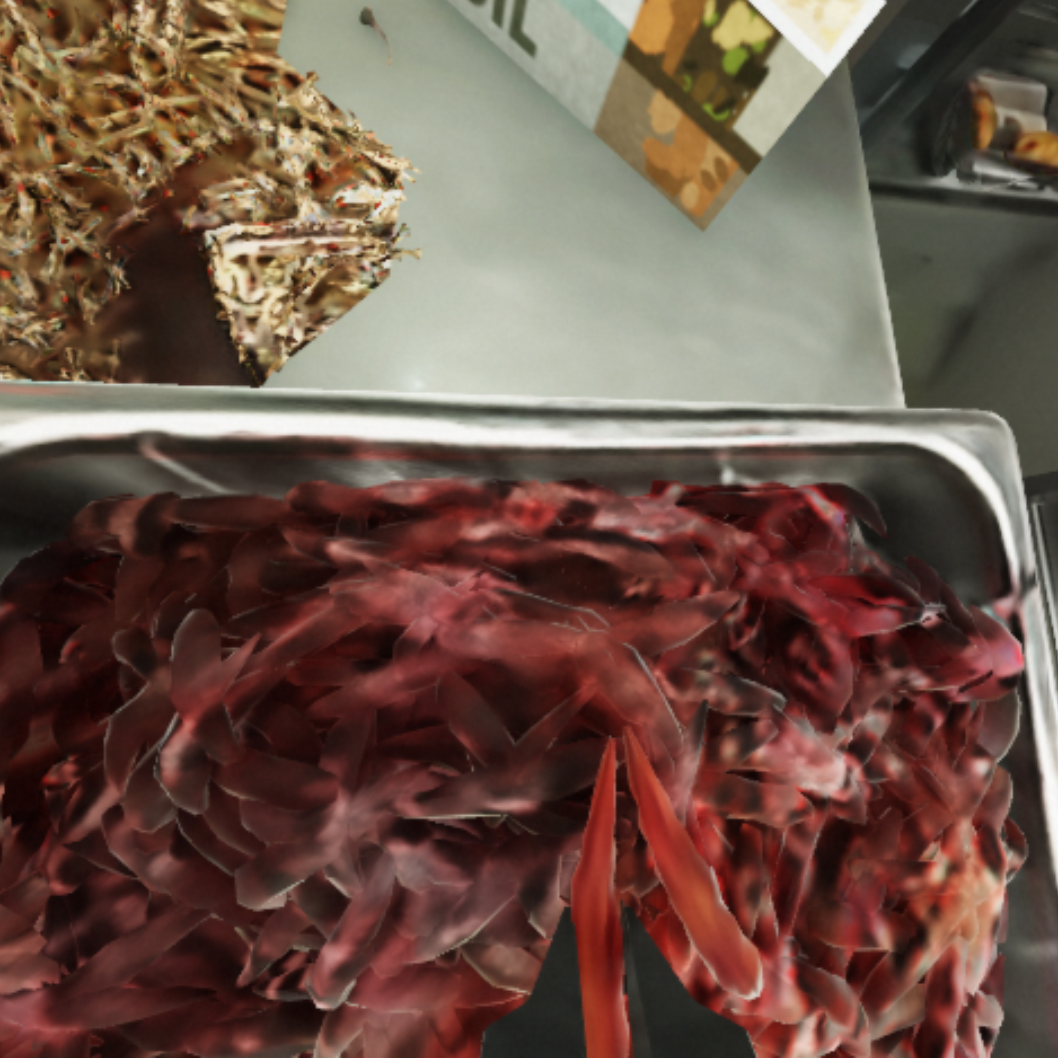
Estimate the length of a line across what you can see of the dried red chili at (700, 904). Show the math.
Physical size ≈ 5.2 cm
Edges: (627, 776), (753, 996)
Size in pixels = √((753 − 627)² + (996 − 776)²) = 254 px
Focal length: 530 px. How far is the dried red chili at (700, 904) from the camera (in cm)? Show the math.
Depth = focal length × physical size / size in pixels = 530 × 5.2 / 254 = 10.9 cm
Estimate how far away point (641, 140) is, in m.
0.267
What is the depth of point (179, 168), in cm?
22.0
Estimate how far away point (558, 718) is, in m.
0.115
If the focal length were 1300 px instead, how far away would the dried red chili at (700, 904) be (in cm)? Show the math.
Depth = focal length × physical size / size in pixels = 1300 × 5.2 / 254 = 26.6 cm
